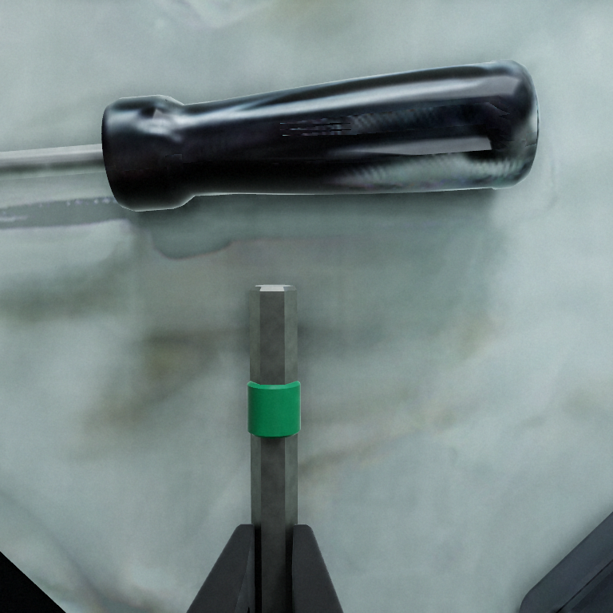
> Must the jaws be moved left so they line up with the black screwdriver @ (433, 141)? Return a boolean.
false
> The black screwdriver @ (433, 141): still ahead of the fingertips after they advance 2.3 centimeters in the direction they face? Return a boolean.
true
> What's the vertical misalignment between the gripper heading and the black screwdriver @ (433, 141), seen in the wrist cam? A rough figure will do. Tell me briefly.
Should be 7 centimeters up.
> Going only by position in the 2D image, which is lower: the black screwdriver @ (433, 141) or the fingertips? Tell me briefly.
In the 2D image, the fingertips appear lower than the black screwdriver @ (433, 141).
